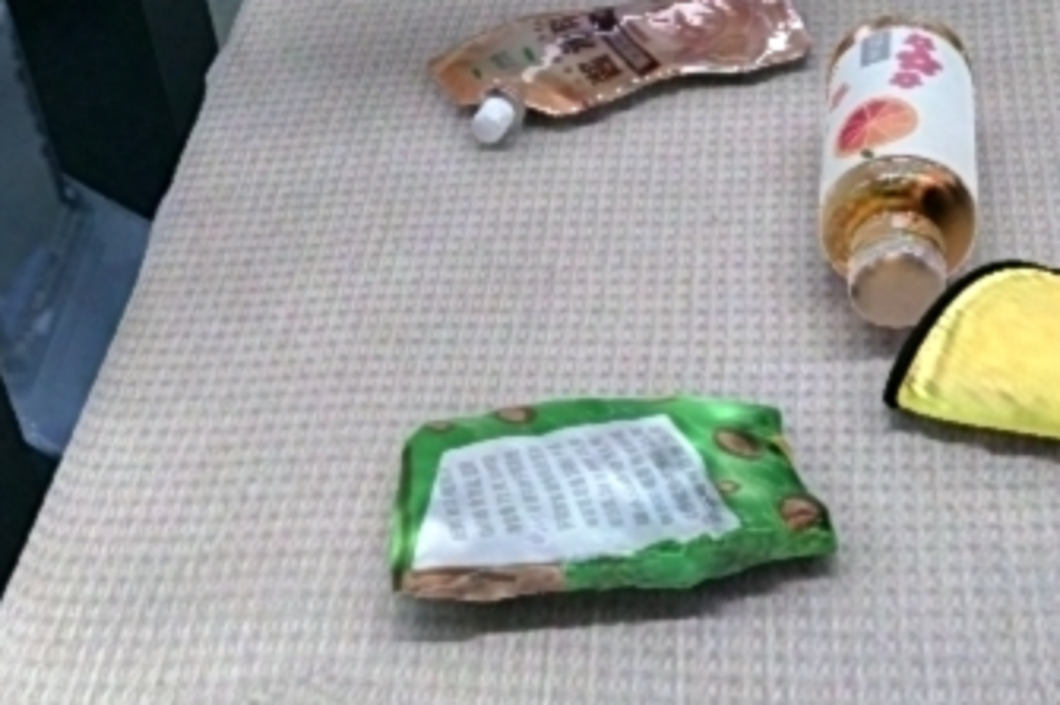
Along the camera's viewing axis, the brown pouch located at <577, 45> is 100 cm out.
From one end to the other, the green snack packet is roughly 16 cm.
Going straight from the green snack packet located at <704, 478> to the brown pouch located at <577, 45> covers 36 cm.
